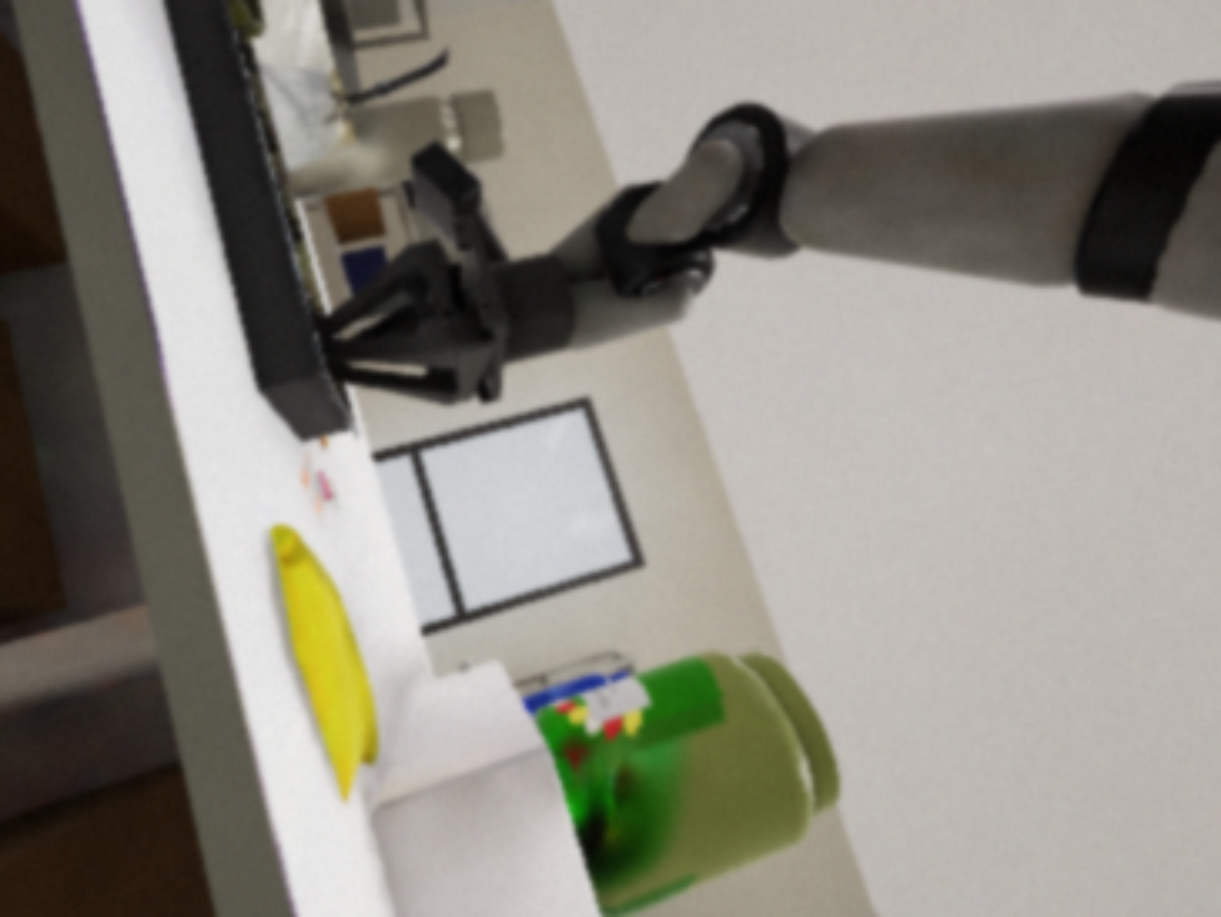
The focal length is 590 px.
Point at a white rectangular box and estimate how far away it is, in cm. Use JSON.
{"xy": [453, 868], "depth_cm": 26.0}
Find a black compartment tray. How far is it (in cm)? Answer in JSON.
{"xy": [232, 118], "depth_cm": 31.4}
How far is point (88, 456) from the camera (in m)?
0.737
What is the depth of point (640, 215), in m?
0.306
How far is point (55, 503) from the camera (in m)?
0.724
